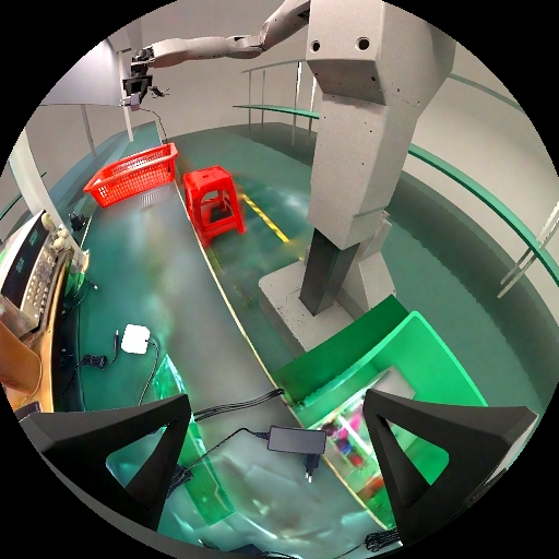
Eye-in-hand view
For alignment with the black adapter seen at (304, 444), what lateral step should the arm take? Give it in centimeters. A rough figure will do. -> right: 3 centimetres
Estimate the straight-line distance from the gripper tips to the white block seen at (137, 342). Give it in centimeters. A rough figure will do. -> approximately 25 centimetres
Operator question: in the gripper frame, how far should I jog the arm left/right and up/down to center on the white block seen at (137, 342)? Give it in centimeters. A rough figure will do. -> left: 20 centimetres; down: 4 centimetres
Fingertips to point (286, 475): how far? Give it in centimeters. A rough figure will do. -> approximately 19 centimetres
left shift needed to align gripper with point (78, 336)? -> yes
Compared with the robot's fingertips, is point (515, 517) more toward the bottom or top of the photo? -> bottom
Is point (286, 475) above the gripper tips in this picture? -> no
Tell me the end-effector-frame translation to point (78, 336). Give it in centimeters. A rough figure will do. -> left: 37 centimetres; down: 6 centimetres; forward: 15 centimetres
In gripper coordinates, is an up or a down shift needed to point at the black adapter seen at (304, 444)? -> down
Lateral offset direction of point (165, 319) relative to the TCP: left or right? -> left
